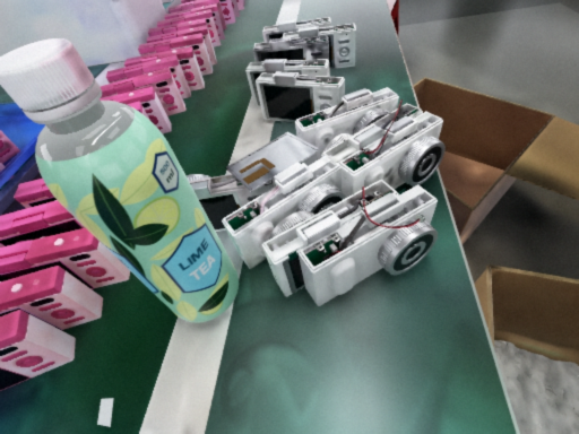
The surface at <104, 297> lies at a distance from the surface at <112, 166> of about 222 mm.
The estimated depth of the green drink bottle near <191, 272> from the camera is 212 mm.
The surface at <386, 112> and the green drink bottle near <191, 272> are 260 mm apart.
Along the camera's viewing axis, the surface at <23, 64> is 118 mm out.
